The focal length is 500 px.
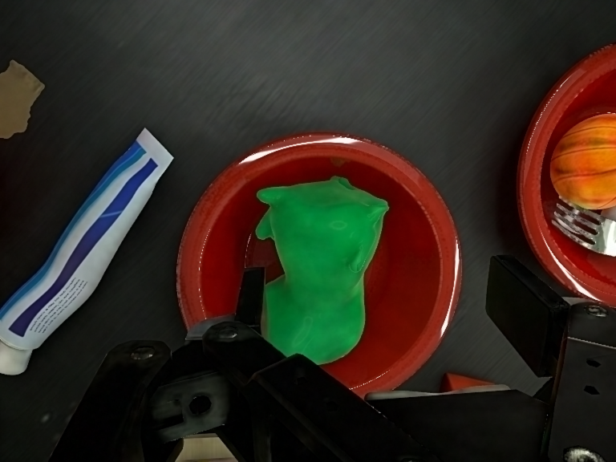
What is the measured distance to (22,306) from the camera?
30.3 centimetres

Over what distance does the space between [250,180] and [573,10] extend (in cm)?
26.0

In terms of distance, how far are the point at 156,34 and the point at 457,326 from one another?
0.294 meters

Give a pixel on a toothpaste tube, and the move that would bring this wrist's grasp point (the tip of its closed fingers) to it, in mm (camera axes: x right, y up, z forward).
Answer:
(102, 207), offset (-145, 30, 123)

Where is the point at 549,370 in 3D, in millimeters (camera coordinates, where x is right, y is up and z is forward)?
(64, -37, 131)

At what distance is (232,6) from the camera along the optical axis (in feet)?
1.058

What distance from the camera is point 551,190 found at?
0.367 m

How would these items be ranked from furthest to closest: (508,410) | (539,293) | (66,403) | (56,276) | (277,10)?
(66,403) > (277,10) > (56,276) > (539,293) > (508,410)

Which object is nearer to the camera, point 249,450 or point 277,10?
point 249,450

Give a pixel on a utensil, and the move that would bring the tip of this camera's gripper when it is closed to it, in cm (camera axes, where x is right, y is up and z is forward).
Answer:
[609,244], offset (18.3, 0.7, 16.6)

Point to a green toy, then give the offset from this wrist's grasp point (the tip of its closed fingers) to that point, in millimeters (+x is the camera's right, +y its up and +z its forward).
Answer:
[305,322], offset (-24, -38, 119)

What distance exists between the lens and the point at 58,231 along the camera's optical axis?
0.330m

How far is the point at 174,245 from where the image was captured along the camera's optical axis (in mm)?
341

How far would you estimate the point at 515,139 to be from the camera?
14.15 inches

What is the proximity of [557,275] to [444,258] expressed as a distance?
0.078 m

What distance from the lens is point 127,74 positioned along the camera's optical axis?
32.1cm

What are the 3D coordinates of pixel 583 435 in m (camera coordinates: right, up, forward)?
(0.043, -0.032, 0.077)

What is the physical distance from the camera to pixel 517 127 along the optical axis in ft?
1.176

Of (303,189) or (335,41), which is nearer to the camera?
(303,189)

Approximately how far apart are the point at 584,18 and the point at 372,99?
163mm
